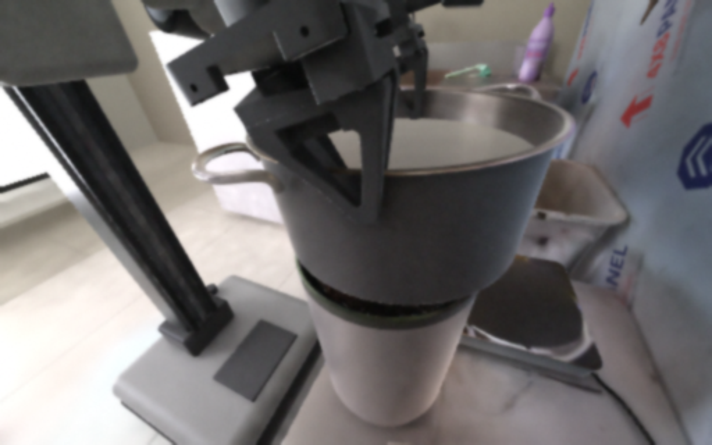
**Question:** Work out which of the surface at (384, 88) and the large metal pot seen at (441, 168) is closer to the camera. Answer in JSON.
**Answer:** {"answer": "surface at (384, 88)"}

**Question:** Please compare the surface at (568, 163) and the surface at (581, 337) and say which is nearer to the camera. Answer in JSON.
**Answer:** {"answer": "surface at (581, 337)"}

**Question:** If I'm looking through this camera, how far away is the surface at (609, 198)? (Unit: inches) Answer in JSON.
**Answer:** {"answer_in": 28.6}

